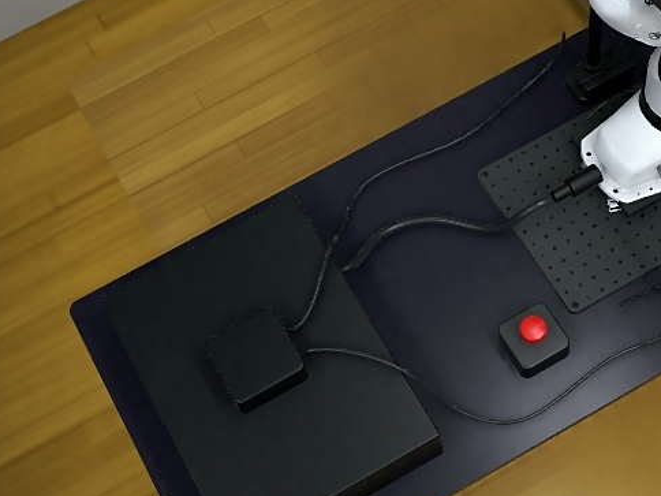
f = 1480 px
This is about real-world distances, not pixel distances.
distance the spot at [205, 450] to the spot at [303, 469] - 0.5 ft.
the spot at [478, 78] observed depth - 11.6 ft.
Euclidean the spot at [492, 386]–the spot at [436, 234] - 0.9 ft.
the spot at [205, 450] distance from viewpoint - 7.4 ft.
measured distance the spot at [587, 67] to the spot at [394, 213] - 1.3 ft.
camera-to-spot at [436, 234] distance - 8.0 ft.
